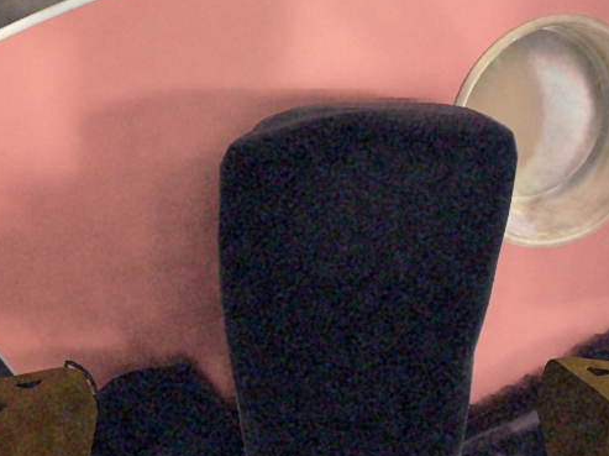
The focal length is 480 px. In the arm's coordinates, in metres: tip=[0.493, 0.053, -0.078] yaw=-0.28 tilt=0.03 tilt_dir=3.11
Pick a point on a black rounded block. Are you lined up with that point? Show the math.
Black rounded block: pixel (353, 418)
Spot straight below the gripper: (316, 366)
Offset right in the picture ≈ 0.008 m
Offset up in the picture ≈ -0.017 m
Picture right, in the arm's axes = (cos(yaw), sin(yaw)) = (cos(-0.28), sin(-0.28)) = (0.961, -0.276)
Picture up, in the arm's axes = (-sin(yaw), cos(yaw)) = (0.276, 0.961)
Move = offset right × picture right + offset up × picture up = 0.008 × (0.961, -0.276) + (-0.017) × (0.276, 0.961) = (0.003, -0.019) m
Target = tip + move = (0.493, 0.053) + (0.003, -0.019) = (0.496, 0.034) m
Distance to move = √(0.003² + (-0.019)²) = 0.019 m
Lined up (within 0.02 m)? 0.019 < 0.02, so yes
